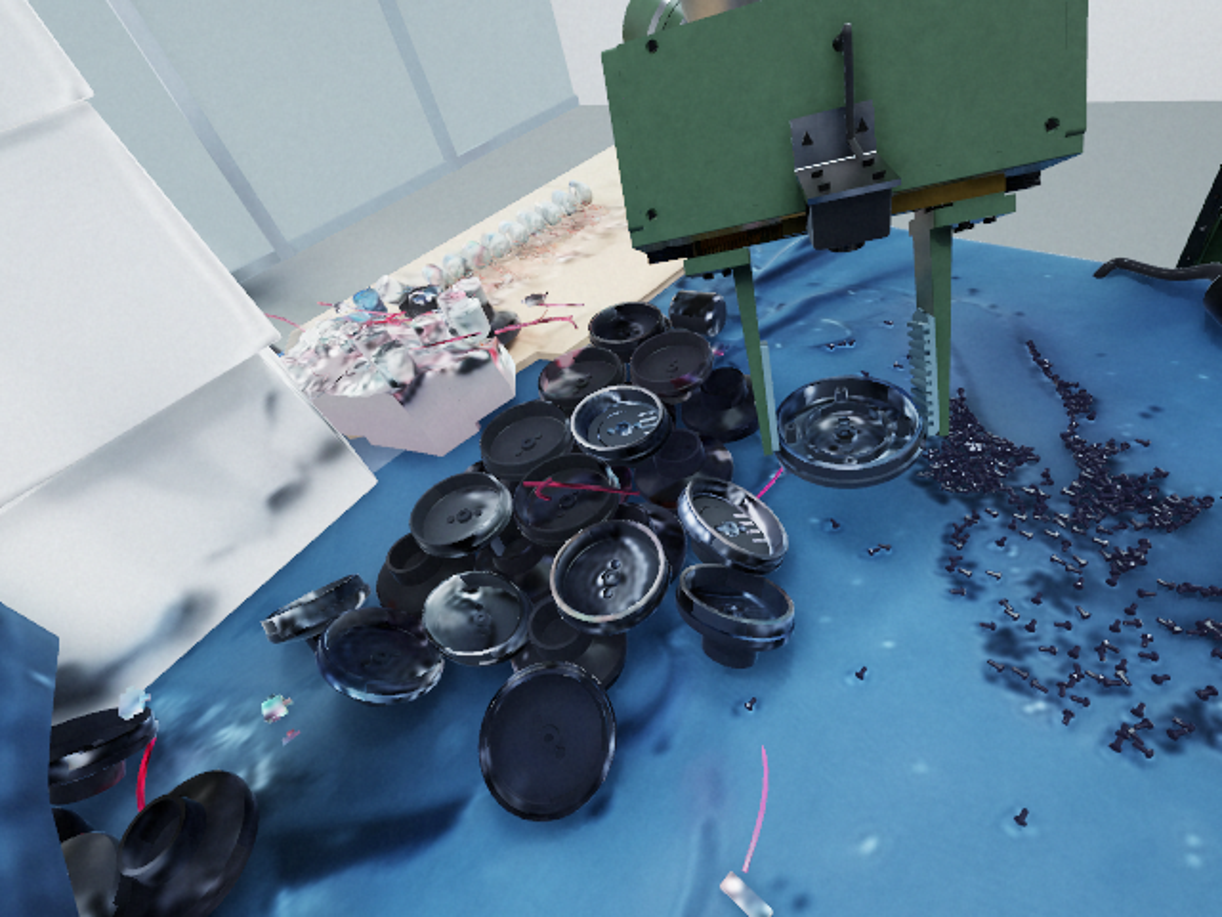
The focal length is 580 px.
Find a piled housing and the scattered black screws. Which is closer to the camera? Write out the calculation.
Piled housing: at (560, 763), depth ≈ 24.6 cm
Scattered black screws: at (1085, 514), depth ≈ 27.8 cm
Compare the depths: 24.6 < 27.8
Closer: piled housing
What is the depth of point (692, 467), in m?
0.335
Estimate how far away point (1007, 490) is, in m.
0.298
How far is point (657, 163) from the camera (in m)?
0.220
